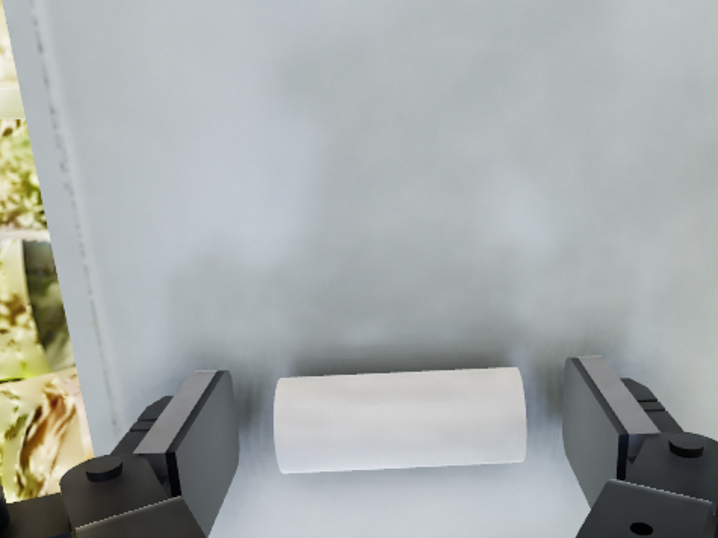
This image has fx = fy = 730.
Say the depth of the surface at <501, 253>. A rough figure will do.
The surface at <501, 253> sits about 6 inches away.
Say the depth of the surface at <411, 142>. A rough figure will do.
The surface at <411, 142> sits about 6 inches away.
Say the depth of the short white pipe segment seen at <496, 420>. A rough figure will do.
The short white pipe segment seen at <496, 420> sits about 5 inches away.
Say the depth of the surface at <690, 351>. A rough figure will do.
The surface at <690, 351> sits about 6 inches away.
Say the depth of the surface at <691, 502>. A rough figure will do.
The surface at <691, 502> sits about 3 inches away.
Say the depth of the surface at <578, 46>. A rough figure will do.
The surface at <578, 46> sits about 5 inches away.
